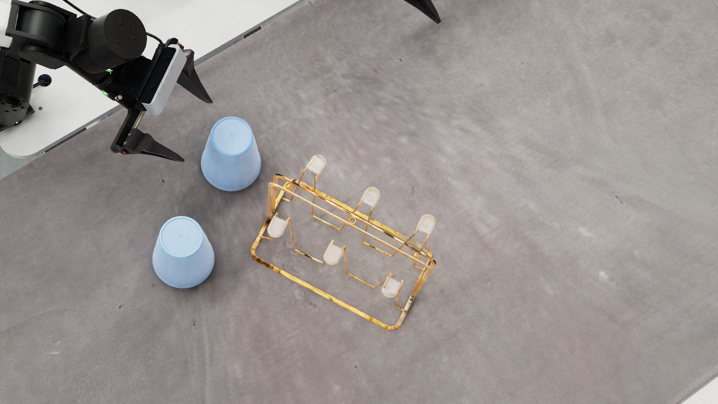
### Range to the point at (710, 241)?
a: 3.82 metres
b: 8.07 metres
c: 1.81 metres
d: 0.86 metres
c

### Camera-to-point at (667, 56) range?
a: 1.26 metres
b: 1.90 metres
b

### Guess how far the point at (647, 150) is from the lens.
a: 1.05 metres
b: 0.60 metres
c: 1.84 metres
c

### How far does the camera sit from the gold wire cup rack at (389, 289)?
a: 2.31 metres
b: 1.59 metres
b

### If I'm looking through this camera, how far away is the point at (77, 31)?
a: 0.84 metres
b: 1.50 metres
b

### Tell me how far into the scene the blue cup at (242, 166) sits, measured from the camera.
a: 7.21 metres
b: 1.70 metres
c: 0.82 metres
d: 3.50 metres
b

